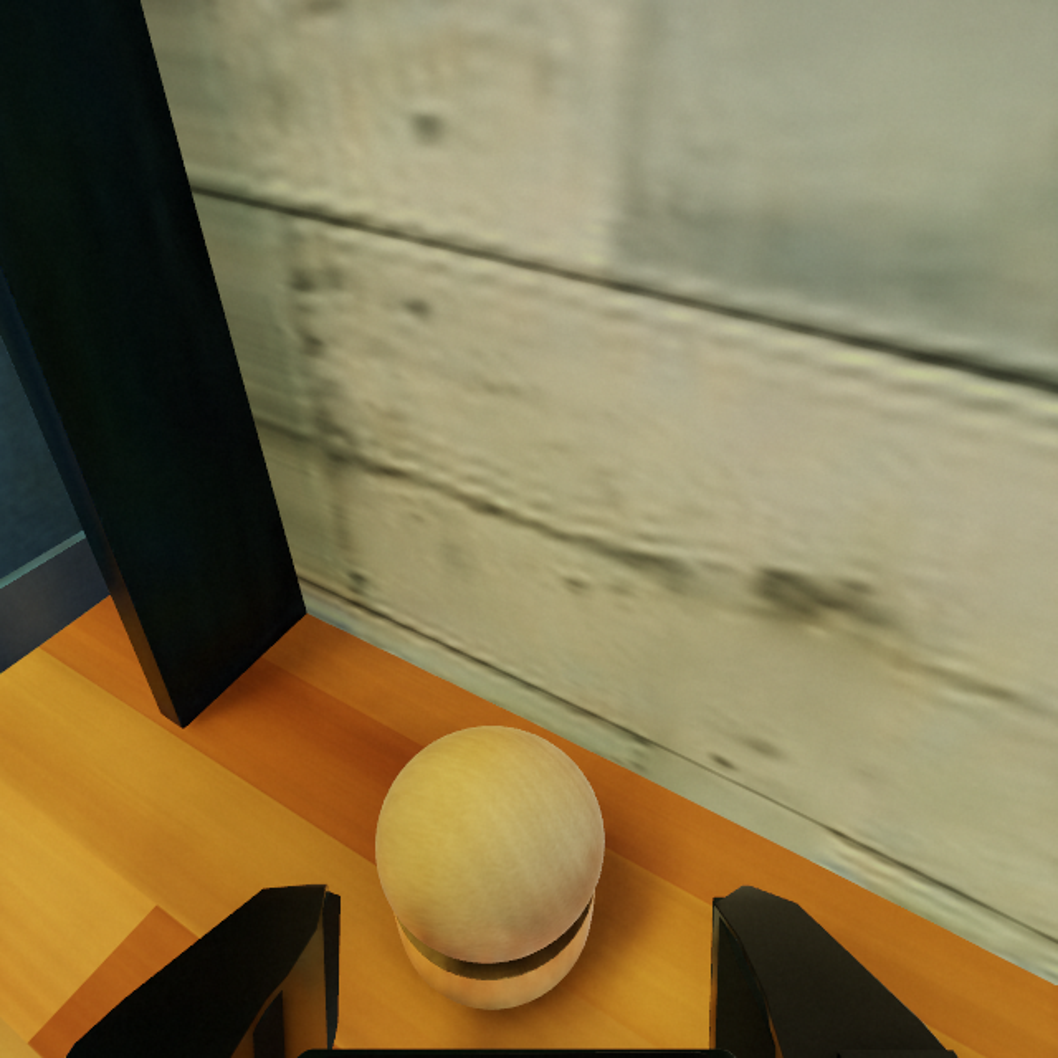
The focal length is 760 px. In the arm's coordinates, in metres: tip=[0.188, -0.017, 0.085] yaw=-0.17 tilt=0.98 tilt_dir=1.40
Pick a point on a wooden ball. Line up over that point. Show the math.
Wooden ball: at (488, 885)
Spot straight below the gripper: (523, 1038)
Offset right in the picture ≈ -0.005 m
Offset up in the picture ≈ 0.009 m
Picture right, in the arm's axes = (cos(yaw), sin(yaw)) = (cos(-0.17), sin(-0.17)) = (0.986, -0.169)
Picture up, in the arm's axes = (-sin(yaw), cos(yaw)) = (0.169, 0.986)
Move = offset right × picture right + offset up × picture up = -0.005 × (0.986, -0.169) + 0.009 × (0.169, 0.986) = (-0.003, 0.010) m
Target = tip + move = (0.188, -0.017) + (-0.003, 0.010) = (0.185, -0.007) m
Distance to move = √((-0.003)² + 0.010²) = 0.010 m
Lined up to begin with (within 0.02 m)? 0.010 < 0.02, so yes
